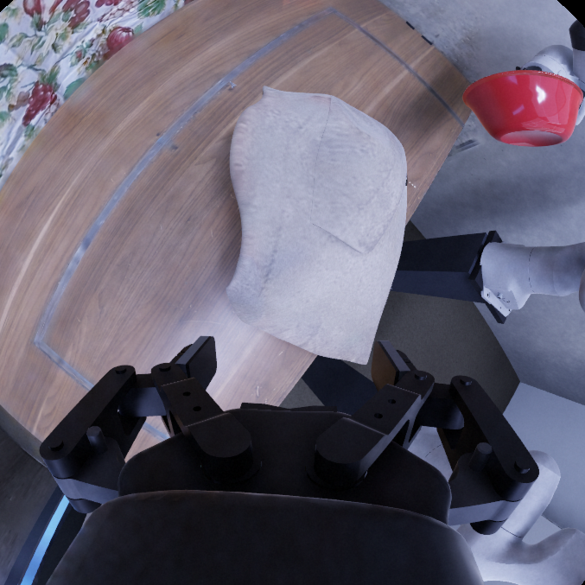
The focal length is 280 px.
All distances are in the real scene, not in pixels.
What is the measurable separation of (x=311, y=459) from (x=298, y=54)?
0.692 metres

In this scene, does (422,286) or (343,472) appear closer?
(343,472)

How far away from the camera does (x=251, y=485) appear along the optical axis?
0.169 ft

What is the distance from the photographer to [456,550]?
0.065 feet

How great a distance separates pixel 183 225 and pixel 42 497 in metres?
1.837

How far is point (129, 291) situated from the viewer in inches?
16.57

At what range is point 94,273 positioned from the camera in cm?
40.1

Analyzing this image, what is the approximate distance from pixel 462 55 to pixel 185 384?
3.421ft

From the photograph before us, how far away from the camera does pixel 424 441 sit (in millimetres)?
459

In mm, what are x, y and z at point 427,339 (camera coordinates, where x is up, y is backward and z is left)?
(-295, -1661, -874)

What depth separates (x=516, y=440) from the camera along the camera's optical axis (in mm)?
55

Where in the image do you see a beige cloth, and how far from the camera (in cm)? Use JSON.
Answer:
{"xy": [329, 186], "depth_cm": 36.0}

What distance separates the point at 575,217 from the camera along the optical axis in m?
0.646

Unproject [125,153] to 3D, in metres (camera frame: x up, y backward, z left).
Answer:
(0.252, -0.398, 0.294)

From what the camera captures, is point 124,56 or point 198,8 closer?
point 124,56

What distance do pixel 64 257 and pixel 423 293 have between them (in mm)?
1031

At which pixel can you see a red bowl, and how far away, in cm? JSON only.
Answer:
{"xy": [535, 119], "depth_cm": 16.7}

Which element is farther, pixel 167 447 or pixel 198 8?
pixel 198 8

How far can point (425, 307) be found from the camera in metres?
1.636
